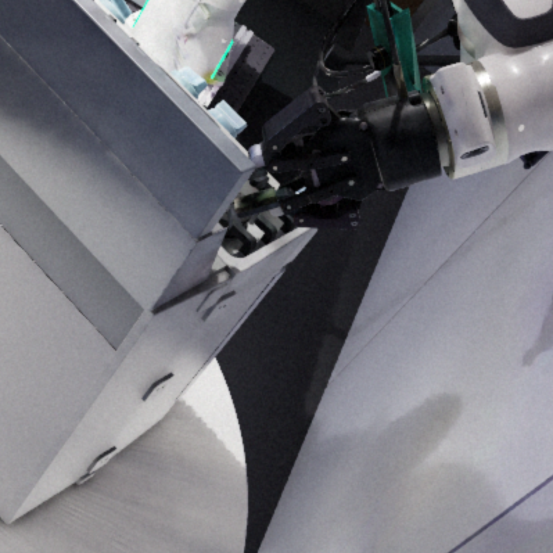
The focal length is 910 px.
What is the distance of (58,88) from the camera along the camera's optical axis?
696mm

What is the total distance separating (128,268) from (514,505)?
764 mm

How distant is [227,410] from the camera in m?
1.196

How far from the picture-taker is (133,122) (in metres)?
0.667

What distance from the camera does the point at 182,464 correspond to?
1.104m

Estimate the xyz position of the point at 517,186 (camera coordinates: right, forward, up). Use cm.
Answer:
(62.4, 230.9, 23.3)

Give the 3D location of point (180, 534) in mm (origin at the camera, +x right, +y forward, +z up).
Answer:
(-108, 1042, -293)

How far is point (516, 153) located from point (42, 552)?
2.030 feet

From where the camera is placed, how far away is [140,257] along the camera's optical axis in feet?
2.327

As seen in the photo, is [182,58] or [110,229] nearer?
[110,229]

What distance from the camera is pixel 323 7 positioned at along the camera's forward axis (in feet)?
6.615

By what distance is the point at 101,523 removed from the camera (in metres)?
1.002

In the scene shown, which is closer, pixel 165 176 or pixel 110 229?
pixel 165 176

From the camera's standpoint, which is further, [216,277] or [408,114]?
[216,277]

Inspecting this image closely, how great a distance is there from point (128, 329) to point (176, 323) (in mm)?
55

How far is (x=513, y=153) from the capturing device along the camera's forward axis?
0.724m

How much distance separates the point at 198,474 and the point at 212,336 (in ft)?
0.794
